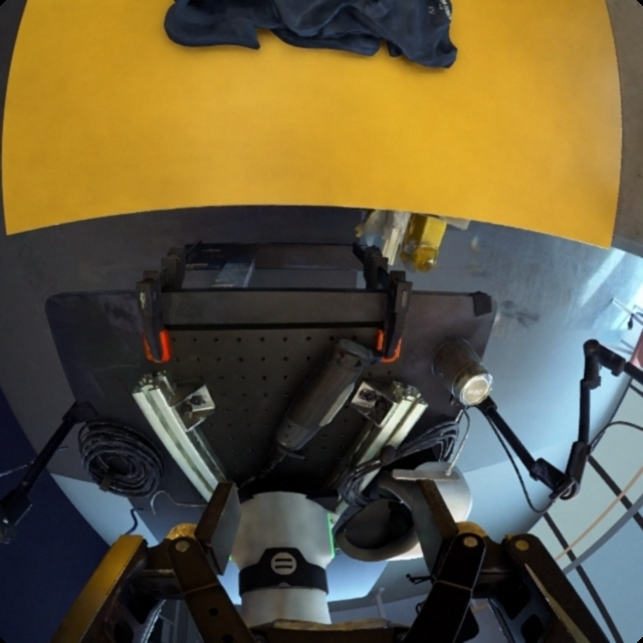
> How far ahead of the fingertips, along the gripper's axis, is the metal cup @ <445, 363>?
9.3in
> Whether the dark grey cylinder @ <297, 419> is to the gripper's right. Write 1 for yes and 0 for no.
0
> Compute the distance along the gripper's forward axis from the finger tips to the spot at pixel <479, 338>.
10.5in
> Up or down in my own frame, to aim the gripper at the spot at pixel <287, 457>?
down
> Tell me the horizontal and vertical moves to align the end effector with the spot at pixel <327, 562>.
0.2in to the right, 11.1in down
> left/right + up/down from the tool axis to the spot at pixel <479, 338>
8.5in to the right, 0.5in up
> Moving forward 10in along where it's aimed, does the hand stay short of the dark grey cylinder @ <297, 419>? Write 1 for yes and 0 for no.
0
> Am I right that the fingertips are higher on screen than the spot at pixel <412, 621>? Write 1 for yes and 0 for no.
1
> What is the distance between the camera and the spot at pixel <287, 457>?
16.5in
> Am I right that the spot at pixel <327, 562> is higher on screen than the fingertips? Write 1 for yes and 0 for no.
0
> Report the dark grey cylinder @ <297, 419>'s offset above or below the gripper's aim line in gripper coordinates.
2.7in down
